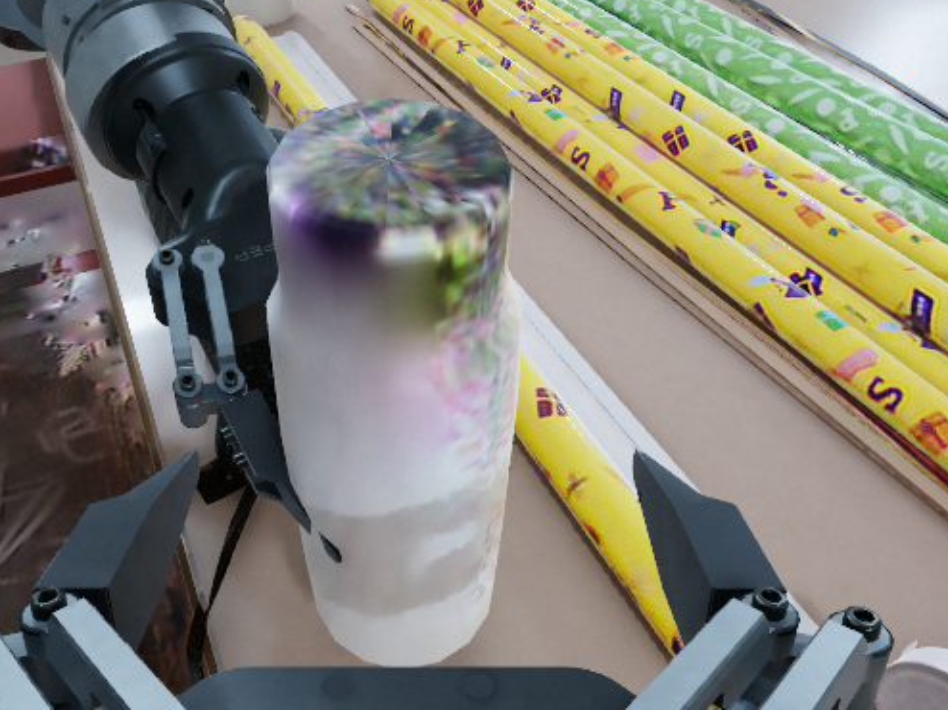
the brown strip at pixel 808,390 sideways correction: Right by 21.3 centimeters
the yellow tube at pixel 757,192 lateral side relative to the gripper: Right
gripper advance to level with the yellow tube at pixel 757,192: 33.3 centimeters
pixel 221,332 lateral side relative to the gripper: Left
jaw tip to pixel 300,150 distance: 7.4 centimeters
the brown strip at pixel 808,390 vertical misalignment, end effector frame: Down by 10.0 centimeters
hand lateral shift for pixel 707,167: Right by 19.0 centimeters
